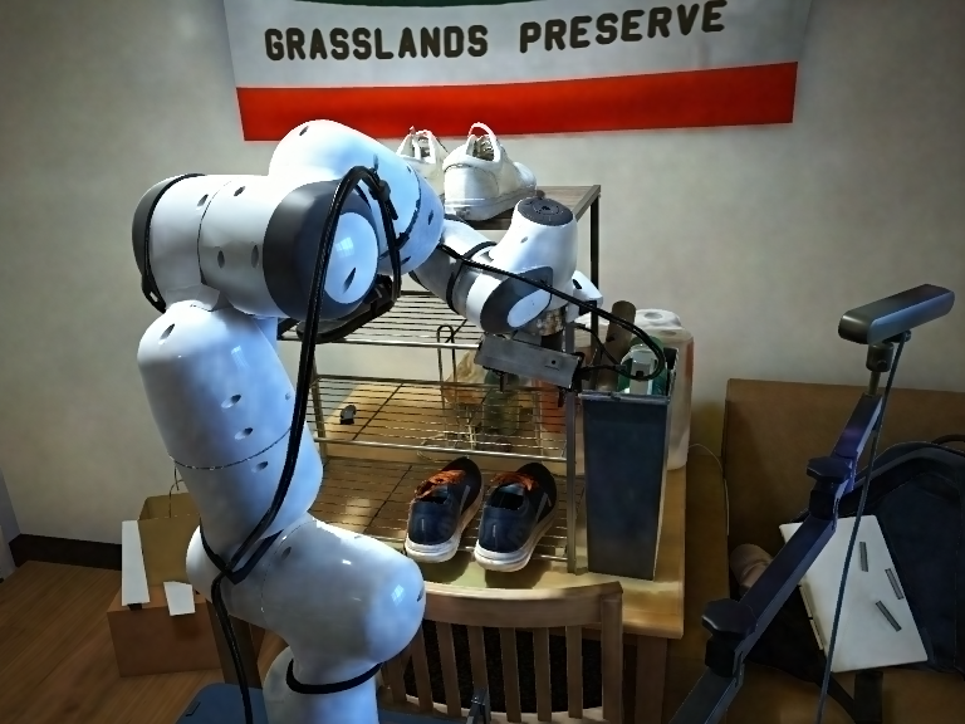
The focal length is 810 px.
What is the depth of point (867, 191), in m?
1.810
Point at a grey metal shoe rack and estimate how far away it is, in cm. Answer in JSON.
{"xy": [569, 424], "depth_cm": 132.0}
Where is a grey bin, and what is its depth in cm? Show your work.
Pixel: (643, 434)
Edges: (584, 456), (667, 464)
Span in pixels = sqrt((667 - 584)^2 + (464 - 456)^2) = 83 px
Actual span: about 13.6 cm
Depth = focal length * actual span / span in pixels = 810 * 13.6 / 83 = 132.7 cm
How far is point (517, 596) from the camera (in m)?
1.219
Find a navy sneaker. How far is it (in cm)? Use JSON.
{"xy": [532, 492], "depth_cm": 145.7}
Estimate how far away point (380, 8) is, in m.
1.891
